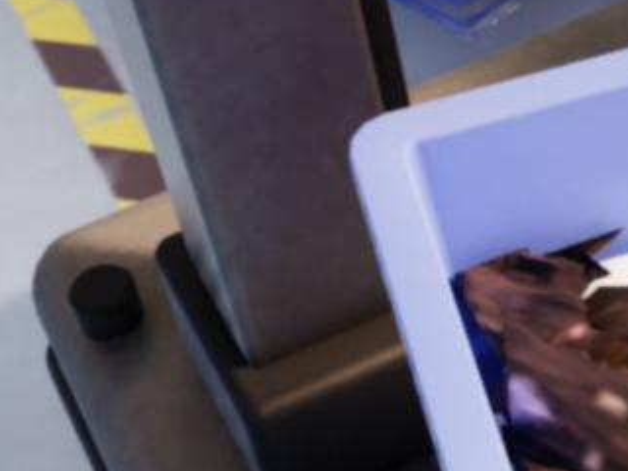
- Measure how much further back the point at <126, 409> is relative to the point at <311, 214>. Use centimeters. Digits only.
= 17.3
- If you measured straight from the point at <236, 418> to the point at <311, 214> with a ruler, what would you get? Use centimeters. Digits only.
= 12.8
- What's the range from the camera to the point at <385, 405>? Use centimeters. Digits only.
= 106.3
